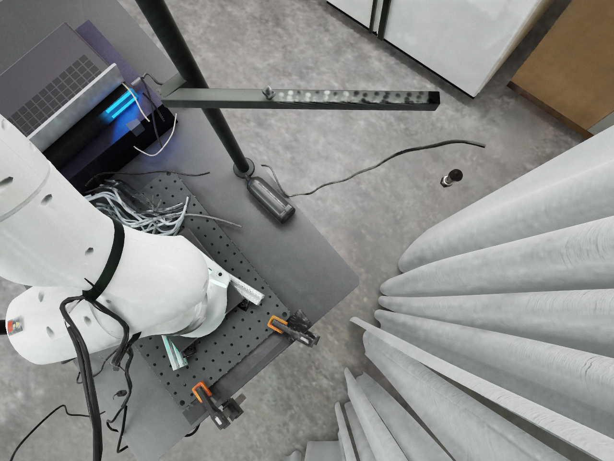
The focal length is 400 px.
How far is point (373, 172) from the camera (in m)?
1.769
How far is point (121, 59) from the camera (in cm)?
92.8
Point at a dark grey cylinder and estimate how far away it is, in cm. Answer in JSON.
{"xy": [266, 192], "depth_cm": 89.8}
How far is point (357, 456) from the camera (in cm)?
154.2
